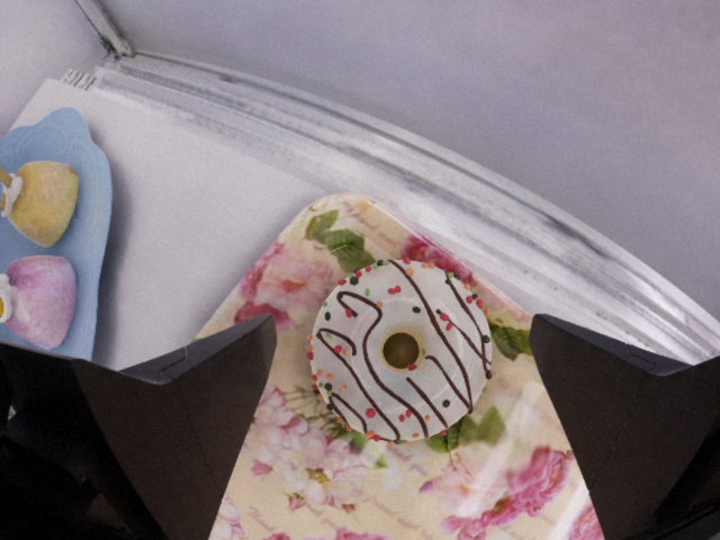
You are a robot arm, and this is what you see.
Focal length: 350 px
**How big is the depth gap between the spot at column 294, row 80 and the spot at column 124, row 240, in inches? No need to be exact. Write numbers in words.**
Three inches

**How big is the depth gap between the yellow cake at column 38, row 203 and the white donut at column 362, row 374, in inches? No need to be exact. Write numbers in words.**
One inch

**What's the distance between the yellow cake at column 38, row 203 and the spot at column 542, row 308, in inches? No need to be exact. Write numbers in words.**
Eleven inches

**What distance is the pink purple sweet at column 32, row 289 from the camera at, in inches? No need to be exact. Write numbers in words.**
Five inches

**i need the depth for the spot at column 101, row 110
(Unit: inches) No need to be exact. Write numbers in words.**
Eight inches

